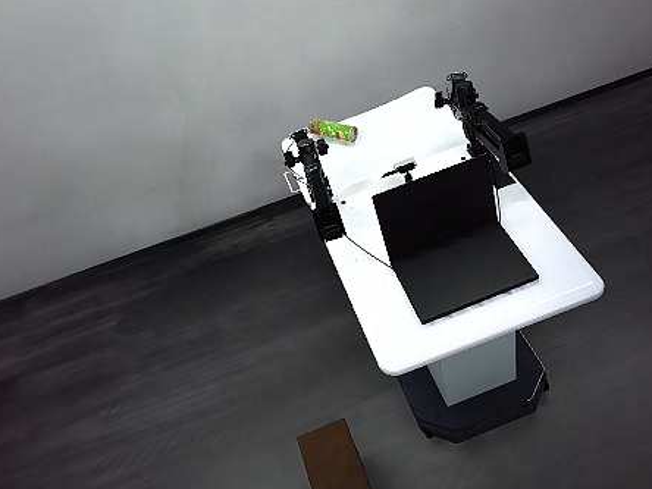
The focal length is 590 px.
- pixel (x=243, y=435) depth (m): 2.45
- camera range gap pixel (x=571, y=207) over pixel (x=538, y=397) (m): 0.68
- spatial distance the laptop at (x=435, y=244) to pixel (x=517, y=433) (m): 0.86
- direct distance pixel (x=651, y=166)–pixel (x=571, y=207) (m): 0.48
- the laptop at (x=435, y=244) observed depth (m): 1.89
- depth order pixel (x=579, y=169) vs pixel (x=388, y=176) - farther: pixel (x=579, y=169)
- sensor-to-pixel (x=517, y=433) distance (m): 2.20
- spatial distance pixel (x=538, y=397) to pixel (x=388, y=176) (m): 0.99
